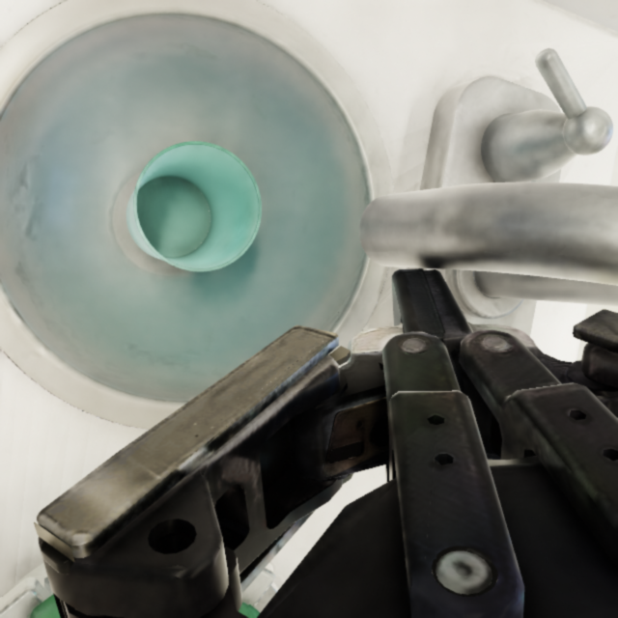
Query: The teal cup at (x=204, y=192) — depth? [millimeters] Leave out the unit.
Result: 310
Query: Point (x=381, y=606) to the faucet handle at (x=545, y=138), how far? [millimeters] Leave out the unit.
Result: 214
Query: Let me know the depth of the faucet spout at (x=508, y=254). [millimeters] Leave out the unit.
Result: 138
